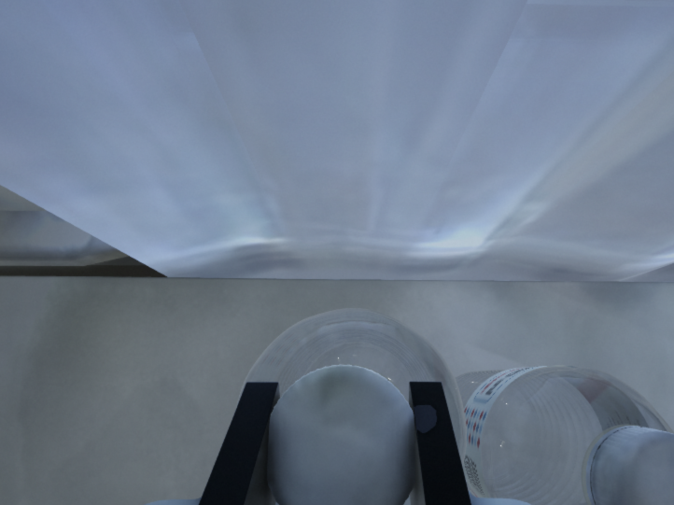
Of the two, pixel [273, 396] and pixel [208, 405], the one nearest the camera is pixel [273, 396].
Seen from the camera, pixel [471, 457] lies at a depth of 189 millimetres.
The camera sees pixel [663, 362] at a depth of 313 millimetres.
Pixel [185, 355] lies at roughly 323 millimetres from the camera.
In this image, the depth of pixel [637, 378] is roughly 311 millimetres.
